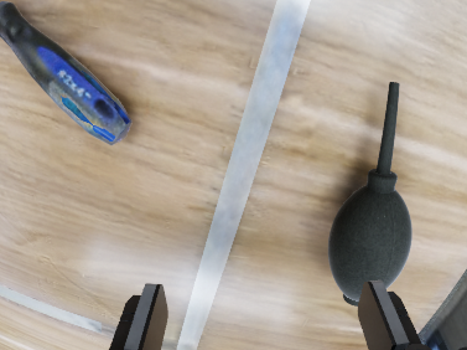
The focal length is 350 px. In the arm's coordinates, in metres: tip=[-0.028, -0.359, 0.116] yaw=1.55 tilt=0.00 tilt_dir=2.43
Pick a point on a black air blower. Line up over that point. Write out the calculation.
Black air blower: at (366, 235)
Where the gripper would land: (257, 196)
Gap right in the image ≈ 0.059 m
Gap up in the image ≈ -0.001 m
Image right, in the arm's axes = (cos(yaw), sin(yaw)) = (cos(1.55), sin(1.55)) = (0.021, 1.000)
Image up, in the arm's axes = (-sin(yaw), cos(yaw)) = (-1.000, 0.021)
Move = gap right × image right + gap up × image up = 0.059 × (0.021, 1.000) + (-0.001) × (-1.000, 0.021) = (0.002, 0.059) m
New position = tip + move = (-0.028, -0.359) + (0.002, 0.059) = (-0.026, -0.300) m
Distance to move = √(0.002² + 0.059²) = 0.059 m
Lined up to begin with (within 0.02 m)? 0.059 ≥ 0.02, so no
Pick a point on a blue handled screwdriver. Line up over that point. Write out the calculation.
Blue handled screwdriver: at (88, 89)
Where the gripper would land: (257, 196)
Gap right in the image ≈ -0.095 m
Gap up in the image ≈ 0.076 m
Image right, in the arm's axes = (cos(yaw), sin(yaw)) = (cos(1.55), sin(1.55)) = (0.021, 1.000)
Image up, in the arm's axes = (-sin(yaw), cos(yaw)) = (-1.000, 0.021)
Move = gap right × image right + gap up × image up = -0.095 × (0.021, 1.000) + 0.076 × (-1.000, 0.021) = (-0.078, -0.093) m
New position = tip + move = (-0.028, -0.359) + (-0.078, -0.093) = (-0.106, -0.452) m
Distance to move = √((-0.078)² + (-0.093)²) = 0.121 m
Lined up to begin with (within 0.02 m)? 0.121 ≥ 0.02, so no
